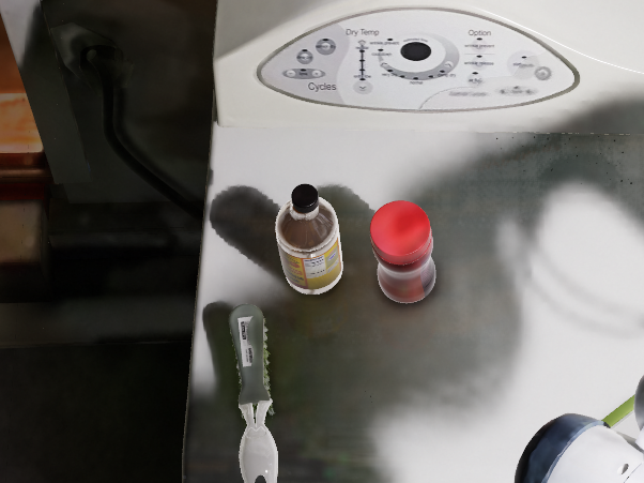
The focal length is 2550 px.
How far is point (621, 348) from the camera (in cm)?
276.3
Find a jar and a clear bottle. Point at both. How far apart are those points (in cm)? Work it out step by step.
Jar: at (409, 276), depth ≈ 274.5 cm
Clear bottle: at (307, 270), depth ≈ 274.9 cm
Offset across the image ≈ 10.9 cm
Depth offset = 274.9 − 274.5 = 0.4 cm
Total distance = √(offset across the image² + depth offset²) = √(10.9² + 0.4²) = 10.9 cm
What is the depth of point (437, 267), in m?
2.819
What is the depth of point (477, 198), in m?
2.851
